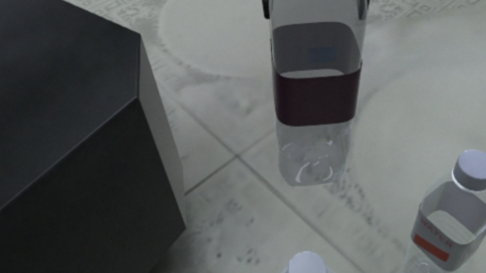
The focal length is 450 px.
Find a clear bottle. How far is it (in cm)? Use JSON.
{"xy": [313, 35], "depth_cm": 21.9}
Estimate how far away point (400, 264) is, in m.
0.51
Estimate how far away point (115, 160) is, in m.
0.37
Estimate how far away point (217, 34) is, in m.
0.83
